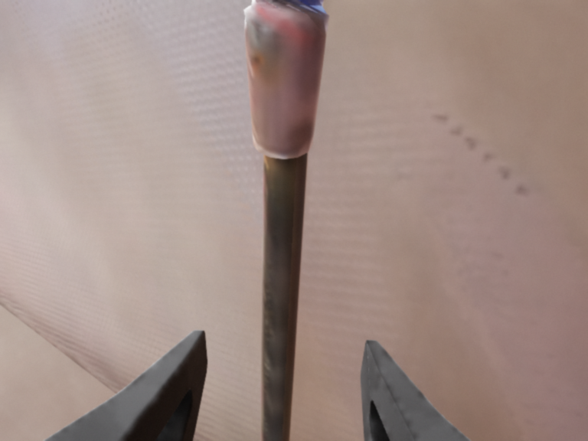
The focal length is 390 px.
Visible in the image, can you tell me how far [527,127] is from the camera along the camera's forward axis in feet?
0.833

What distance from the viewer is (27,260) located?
2.585 feet

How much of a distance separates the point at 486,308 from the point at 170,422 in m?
0.288

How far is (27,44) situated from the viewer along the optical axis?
51.6 cm

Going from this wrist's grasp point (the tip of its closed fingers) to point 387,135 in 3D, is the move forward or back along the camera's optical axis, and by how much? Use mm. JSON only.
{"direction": "forward", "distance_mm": 197}

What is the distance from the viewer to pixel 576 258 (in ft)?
0.873

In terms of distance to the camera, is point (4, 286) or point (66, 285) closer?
point (66, 285)

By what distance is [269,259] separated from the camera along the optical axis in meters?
0.158

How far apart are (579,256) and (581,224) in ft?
0.075

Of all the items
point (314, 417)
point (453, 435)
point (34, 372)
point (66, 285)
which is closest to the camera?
point (453, 435)

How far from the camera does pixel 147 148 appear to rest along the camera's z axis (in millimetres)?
463

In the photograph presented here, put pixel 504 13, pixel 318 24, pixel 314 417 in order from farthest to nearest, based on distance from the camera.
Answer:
pixel 314 417 → pixel 504 13 → pixel 318 24

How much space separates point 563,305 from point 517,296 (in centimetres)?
2.9

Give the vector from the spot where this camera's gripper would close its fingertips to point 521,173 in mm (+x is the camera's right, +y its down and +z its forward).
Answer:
(158, -69, 158)

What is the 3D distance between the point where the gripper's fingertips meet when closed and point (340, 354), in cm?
33.2

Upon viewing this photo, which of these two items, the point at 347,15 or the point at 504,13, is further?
the point at 347,15

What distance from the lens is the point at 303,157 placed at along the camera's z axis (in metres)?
0.141

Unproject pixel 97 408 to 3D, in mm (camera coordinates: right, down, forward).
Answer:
(-34, 32, 67)

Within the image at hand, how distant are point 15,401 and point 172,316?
46.4cm

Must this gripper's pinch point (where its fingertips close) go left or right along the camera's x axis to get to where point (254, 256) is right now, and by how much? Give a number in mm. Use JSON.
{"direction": "left", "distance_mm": 41}

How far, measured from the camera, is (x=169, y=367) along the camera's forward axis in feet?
0.271

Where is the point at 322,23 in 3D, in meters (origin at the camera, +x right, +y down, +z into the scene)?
(0.008, -0.056, 0.111)

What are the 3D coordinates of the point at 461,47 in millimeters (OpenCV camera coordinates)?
(111, -115, 257)

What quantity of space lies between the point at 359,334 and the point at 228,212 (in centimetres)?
19.0

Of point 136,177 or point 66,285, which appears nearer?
point 136,177

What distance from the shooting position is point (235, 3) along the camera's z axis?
1.094ft

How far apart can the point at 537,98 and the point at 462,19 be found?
0.070 metres
